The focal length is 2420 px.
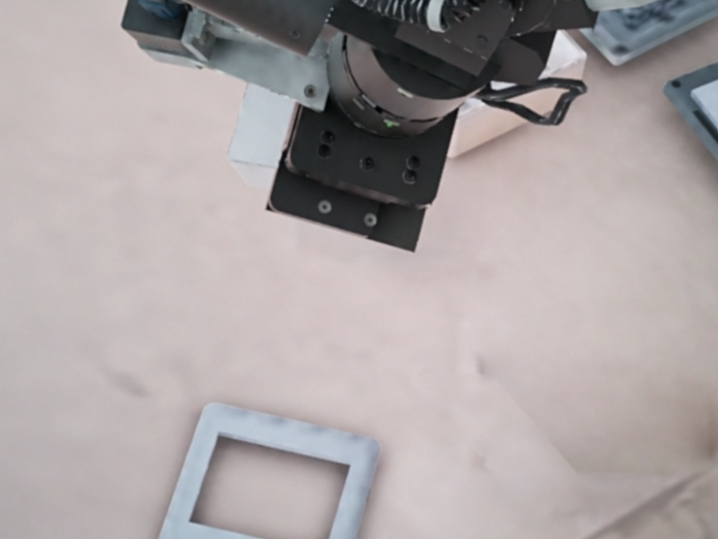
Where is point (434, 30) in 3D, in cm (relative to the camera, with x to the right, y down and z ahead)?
(2.7, -8.6, 87.4)

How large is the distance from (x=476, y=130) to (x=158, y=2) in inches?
11.61

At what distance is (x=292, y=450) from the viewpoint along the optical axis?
1.14 m

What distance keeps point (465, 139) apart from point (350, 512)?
23.2 centimetres

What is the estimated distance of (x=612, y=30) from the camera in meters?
1.30

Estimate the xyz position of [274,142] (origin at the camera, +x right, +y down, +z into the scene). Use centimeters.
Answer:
(-3.8, -5.7, 109.7)

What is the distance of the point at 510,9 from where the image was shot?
2.806 ft

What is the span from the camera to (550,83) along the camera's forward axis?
94.0 cm

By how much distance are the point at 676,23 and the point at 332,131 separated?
345mm

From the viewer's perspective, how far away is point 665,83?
4.152 ft

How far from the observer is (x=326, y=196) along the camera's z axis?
103.7 centimetres

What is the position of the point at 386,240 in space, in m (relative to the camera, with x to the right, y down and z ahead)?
(0.012, -0.012, 1.046)

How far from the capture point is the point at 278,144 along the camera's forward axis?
109.6cm

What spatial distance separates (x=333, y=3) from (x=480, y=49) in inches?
2.76

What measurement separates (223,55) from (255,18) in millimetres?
106

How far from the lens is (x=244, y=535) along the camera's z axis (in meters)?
1.11

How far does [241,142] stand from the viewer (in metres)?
1.10
